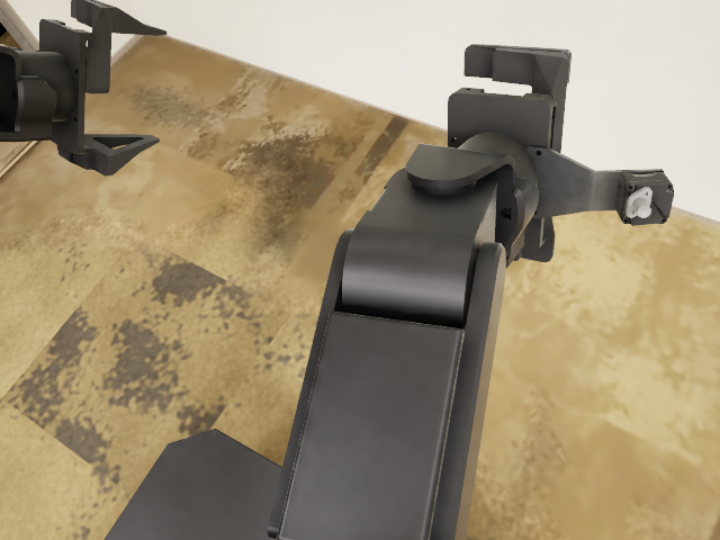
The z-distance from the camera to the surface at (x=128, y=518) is 112.4 centimeters.
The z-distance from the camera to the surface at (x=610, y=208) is 41.2 centimeters.
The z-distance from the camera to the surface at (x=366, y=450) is 28.2 centimeters.
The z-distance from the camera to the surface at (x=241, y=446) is 114.8 centimeters.
